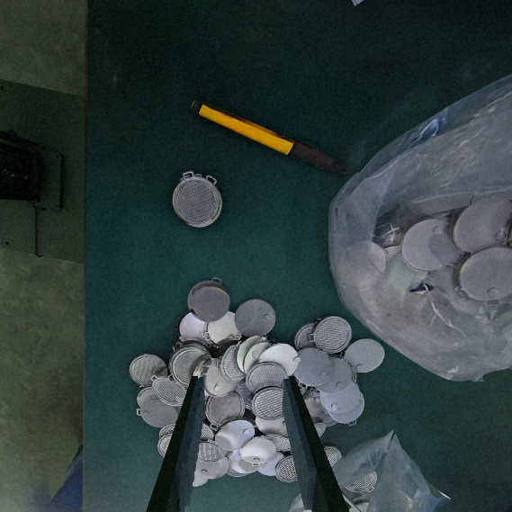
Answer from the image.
Question: Relative to where the hand is now, is the metal disc near (271,401) left or right?
(a) right
(b) left
Answer: a

Question: How far must the arm move sideways so the gripper is aligned with pixel (417,500)?
(a) right: 17 cm
(b) left: 17 cm
Answer: a

Question: Quick one: gripper-relative move to pixel (477,275), all three components?
(a) left: 18 cm; up: 6 cm; forward: 5 cm
(b) right: 18 cm; down: 6 cm; forward: 5 cm
(c) left: 18 cm; down: 6 cm; forward: 5 cm
(d) right: 18 cm; up: 6 cm; forward: 5 cm
Answer: d

